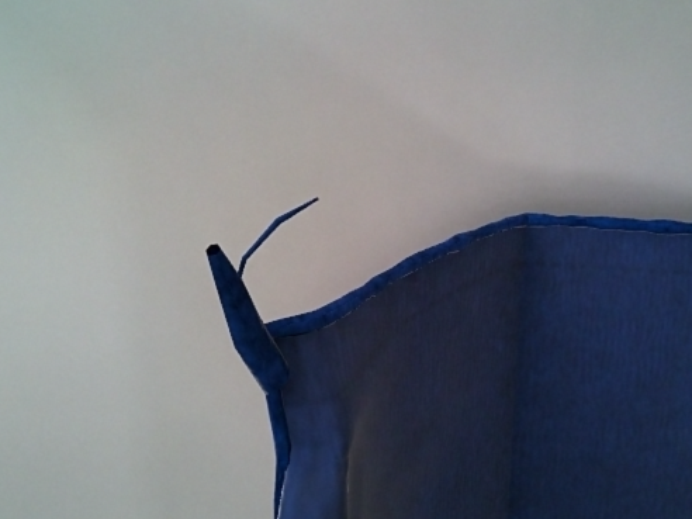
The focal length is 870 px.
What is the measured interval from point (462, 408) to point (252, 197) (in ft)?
0.219

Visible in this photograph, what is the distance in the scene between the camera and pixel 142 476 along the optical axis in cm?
21.5

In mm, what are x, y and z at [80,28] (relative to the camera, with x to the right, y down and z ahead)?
(-59, -51, 192)

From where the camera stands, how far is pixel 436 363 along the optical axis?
151 mm

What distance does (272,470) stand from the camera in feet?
0.680

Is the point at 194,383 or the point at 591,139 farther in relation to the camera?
the point at 194,383

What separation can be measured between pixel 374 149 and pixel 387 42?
2.2cm

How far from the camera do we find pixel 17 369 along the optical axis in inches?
8.48

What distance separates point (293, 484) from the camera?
10.9cm

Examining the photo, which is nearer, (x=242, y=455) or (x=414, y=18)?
(x=414, y=18)

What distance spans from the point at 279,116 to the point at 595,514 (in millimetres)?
108

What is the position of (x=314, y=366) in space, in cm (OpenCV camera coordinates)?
(-0.4, 1.4, 11.6)

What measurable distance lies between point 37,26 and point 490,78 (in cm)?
10.1

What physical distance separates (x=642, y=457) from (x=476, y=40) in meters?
0.092

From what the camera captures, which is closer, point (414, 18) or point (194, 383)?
point (414, 18)

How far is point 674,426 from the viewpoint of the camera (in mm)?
177

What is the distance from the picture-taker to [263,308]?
19.8 centimetres

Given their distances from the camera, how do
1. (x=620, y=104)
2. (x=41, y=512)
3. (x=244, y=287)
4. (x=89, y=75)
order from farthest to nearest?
(x=41, y=512) → (x=89, y=75) → (x=620, y=104) → (x=244, y=287)

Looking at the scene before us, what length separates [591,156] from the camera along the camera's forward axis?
176 millimetres

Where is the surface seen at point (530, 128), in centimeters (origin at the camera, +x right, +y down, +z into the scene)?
(3.8, -2.7, 17.7)

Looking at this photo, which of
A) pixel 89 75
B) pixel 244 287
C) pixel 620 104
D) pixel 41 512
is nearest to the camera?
pixel 244 287

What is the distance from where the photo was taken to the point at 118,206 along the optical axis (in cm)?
20.0
